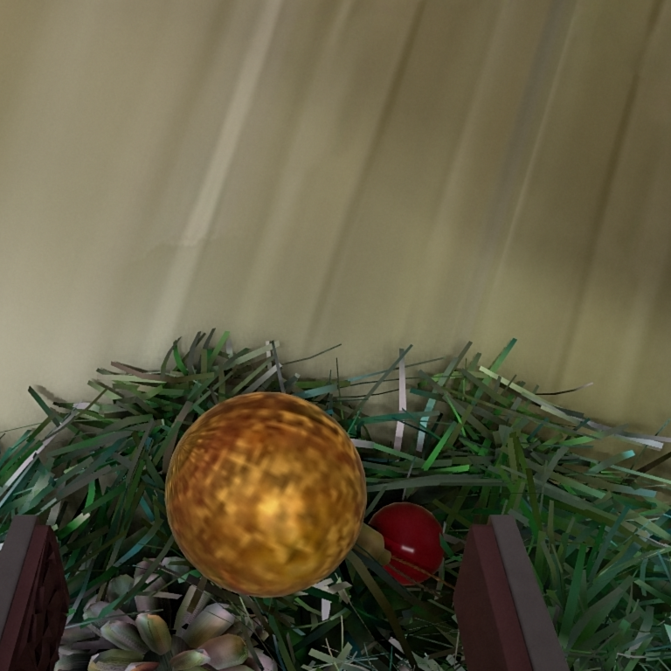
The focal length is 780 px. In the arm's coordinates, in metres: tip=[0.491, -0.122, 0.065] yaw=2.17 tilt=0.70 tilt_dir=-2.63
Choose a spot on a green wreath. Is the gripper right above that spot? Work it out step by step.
Green wreath: pixel (111, 613)
Spot straight below the gripper: (259, 544)
Offset right in the image: about -0.029 m
Offset up in the image: about -0.020 m
Image right, in the arm's axes = (cos(yaw), sin(yaw)) = (cos(2.17), sin(2.17)) = (-0.564, 0.826)
Image up, in the arm's axes = (-sin(yaw), cos(yaw)) = (-0.826, -0.564)
Move = offset right * image right + offset up * image up = -0.029 * (-0.564, 0.826) + (-0.020) * (-0.826, -0.564) = (0.033, -0.013) m
Goal = tip + move = (0.491, -0.122) + (0.033, -0.013) = (0.524, -0.135) m
Length of the move = sqrt(0.033^2 + (-0.013)^2) = 0.035 m
Lined up (within 0.02 m)? 0.035 >= 0.02, so no
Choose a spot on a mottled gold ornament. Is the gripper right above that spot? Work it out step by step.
Mottled gold ornament: pixel (245, 458)
Spot straight below the gripper: (259, 544)
Offset right in the image: about -0.003 m
Offset up in the image: about 0.014 m
Image right, in the arm's axes = (cos(yaw), sin(yaw)) = (cos(2.17), sin(2.17)) = (-0.564, 0.826)
Image up, in the arm's axes = (-sin(yaw), cos(yaw)) = (-0.826, -0.564)
Move = offset right * image right + offset up * image up = -0.003 * (-0.564, 0.826) + 0.014 * (-0.826, -0.564) = (-0.010, -0.010) m
Goal = tip + move = (0.491, -0.122) + (-0.010, -0.010) = (0.481, -0.132) m
Length of the move = sqrt((-0.010)^2 + (-0.010)^2) = 0.014 m
Lined up (within 0.02 m)? 0.014 < 0.02, so yes
